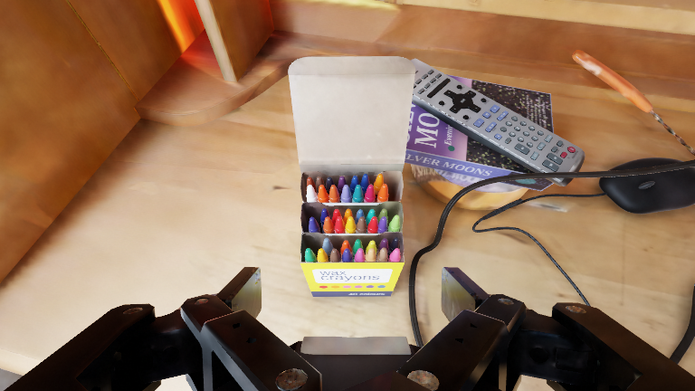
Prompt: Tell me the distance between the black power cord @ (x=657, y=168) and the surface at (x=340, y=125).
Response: 24.5 centimetres

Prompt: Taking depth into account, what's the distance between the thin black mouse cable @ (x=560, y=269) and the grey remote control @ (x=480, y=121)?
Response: 15.7 centimetres

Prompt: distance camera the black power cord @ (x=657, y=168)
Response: 24.2 centimetres

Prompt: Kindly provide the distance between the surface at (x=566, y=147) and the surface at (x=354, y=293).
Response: 22.8 centimetres

